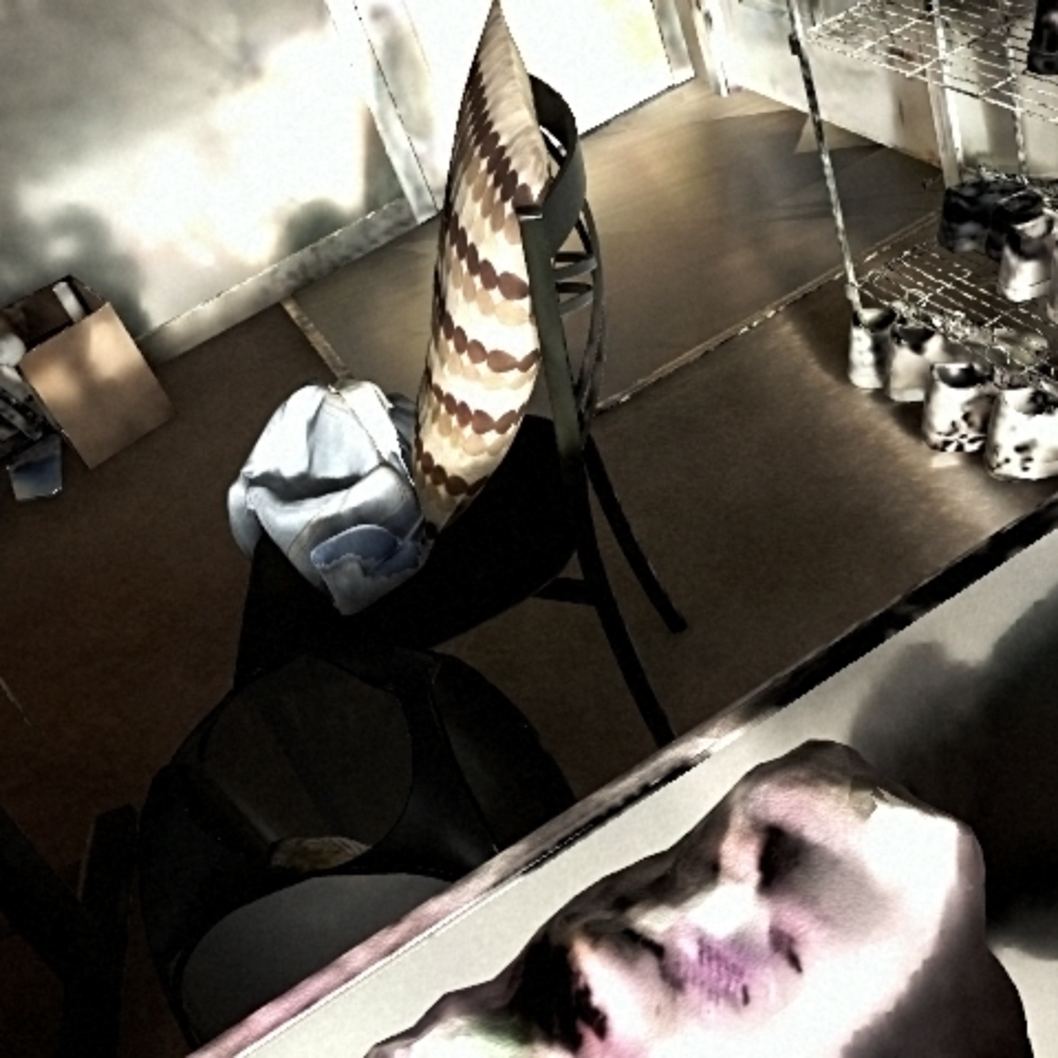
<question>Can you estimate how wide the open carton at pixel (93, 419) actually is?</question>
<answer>0.24 meters</answer>
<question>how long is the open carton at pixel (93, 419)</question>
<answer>0.43 meters</answer>
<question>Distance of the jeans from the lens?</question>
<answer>1.71 meters</answer>
